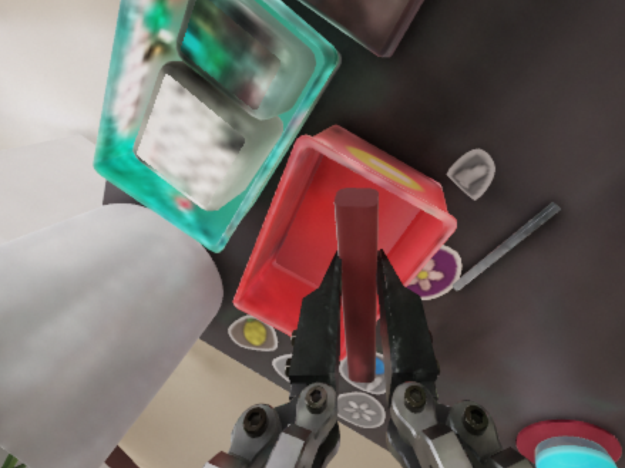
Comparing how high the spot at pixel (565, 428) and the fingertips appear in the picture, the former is lower.
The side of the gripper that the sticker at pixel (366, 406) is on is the right.
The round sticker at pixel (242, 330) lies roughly 24 cm from the fingertips.
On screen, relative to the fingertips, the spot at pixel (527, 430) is lower.
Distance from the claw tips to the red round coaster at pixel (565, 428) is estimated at 31 cm.
